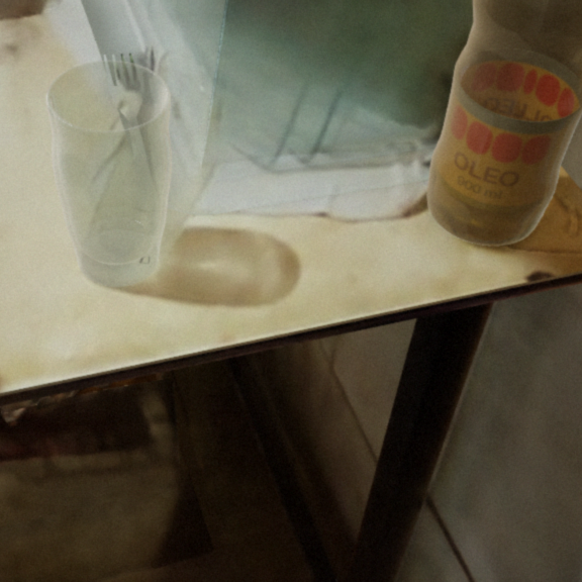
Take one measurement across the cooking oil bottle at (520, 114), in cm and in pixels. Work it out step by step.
Real size ≈ 7.6 cm
Edges: (449, 94), (574, 129)
Apparent size = √((574 - 449)² + (129 - 94)²) = 130 px
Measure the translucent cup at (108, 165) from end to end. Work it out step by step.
Real size ≈ 13.4 cm
Edges: (107, 60), (111, 285)
Apparent size = √((111 - 107)² + (285 - 60)²) = 225 px
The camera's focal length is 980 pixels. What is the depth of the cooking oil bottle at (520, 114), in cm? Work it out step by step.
Distance = focal length · real size / apparent size = 980 · 7.6 / 130 = 57.3 cm
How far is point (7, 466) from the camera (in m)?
1.227
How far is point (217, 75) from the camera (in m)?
0.630
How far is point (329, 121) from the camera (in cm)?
67.5
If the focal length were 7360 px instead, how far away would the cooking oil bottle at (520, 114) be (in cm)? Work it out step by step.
Distance = focal length · real size / apparent size = 7360 · 7.6 / 130 = 430.3 cm
